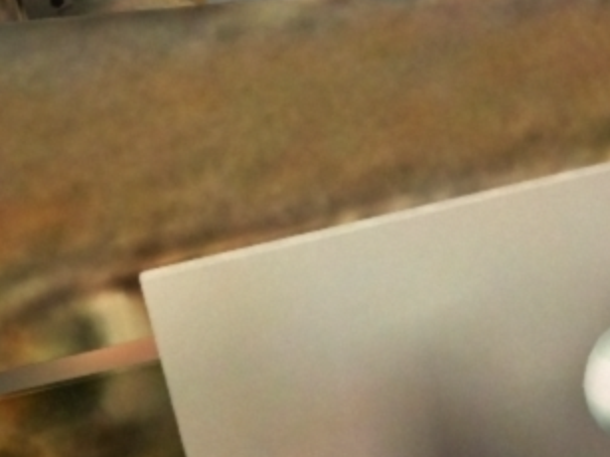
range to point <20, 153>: 26.6 centimeters
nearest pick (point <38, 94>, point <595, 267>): point <38, 94>
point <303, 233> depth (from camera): 29.2 centimeters
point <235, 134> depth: 28.1 centimeters
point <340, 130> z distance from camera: 28.9 centimeters
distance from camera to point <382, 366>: 29.6 centimeters
